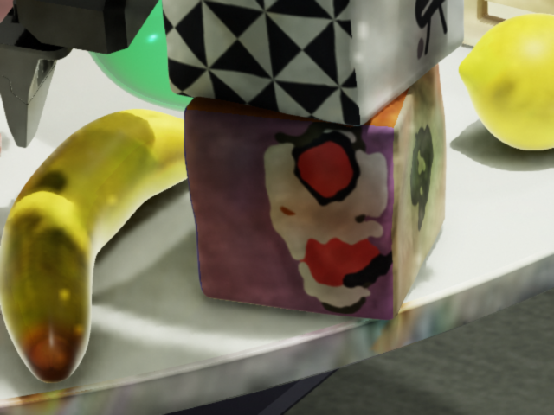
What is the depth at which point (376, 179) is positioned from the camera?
76.7 centimetres

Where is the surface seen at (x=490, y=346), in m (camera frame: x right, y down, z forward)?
(0.209, 0.136, 2.196)

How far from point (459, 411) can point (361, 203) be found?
134.5cm

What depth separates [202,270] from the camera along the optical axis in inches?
31.80

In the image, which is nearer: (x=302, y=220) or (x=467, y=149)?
(x=302, y=220)

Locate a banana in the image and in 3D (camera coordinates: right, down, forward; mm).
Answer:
[64,244], at (-75, 13, 790)

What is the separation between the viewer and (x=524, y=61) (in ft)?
2.874

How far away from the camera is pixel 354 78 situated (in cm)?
74.7

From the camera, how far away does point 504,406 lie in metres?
2.099

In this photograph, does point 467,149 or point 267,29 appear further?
point 467,149

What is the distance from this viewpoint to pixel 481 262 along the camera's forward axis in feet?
2.719

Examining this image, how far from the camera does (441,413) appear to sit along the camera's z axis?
209.4 cm

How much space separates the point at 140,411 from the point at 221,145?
3.80 inches

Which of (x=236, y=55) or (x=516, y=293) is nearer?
(x=236, y=55)

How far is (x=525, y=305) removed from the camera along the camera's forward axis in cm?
226.1

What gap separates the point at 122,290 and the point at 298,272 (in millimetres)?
72

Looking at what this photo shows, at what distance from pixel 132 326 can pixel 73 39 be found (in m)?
0.105

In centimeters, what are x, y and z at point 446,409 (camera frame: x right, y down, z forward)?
(15.9, 19.0, 210.0)
